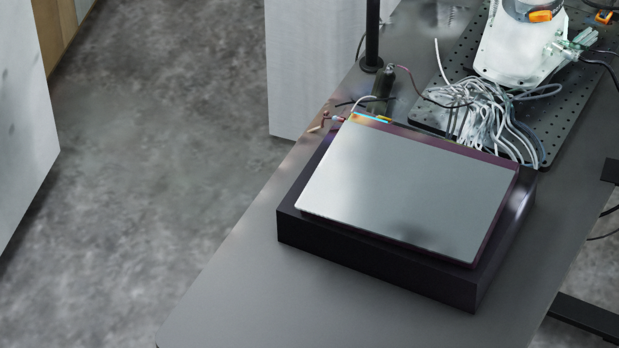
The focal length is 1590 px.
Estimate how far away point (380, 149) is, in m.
2.964
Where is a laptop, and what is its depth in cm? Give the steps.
Pixel: (388, 202)
Opposite edges: (321, 159), (499, 217)
Size in the image = sqrt((499 - 321)^2 + (217 - 159)^2) = 187 px
True size ≈ 34.7 cm
Distance from the camera = focal length * true size / size in the image = 1590 * 34.7 / 187 = 295.0 cm
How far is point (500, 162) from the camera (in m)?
2.940
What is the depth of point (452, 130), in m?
3.126
